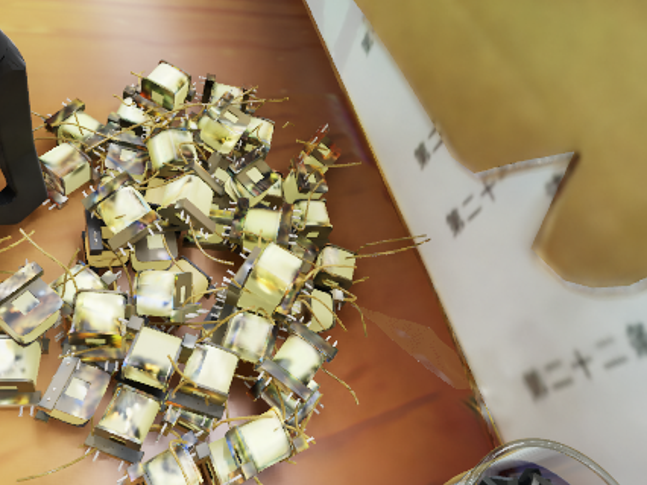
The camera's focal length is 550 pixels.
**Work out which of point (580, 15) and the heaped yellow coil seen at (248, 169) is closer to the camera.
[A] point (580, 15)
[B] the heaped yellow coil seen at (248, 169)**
A

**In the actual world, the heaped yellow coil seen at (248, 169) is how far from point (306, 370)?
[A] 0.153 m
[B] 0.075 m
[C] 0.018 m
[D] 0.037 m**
B

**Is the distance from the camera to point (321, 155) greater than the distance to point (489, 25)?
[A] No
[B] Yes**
B

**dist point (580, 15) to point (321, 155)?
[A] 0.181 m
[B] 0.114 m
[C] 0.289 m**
B

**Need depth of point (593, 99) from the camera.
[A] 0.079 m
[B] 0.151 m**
B

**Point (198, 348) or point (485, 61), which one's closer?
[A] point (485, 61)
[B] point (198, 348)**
B

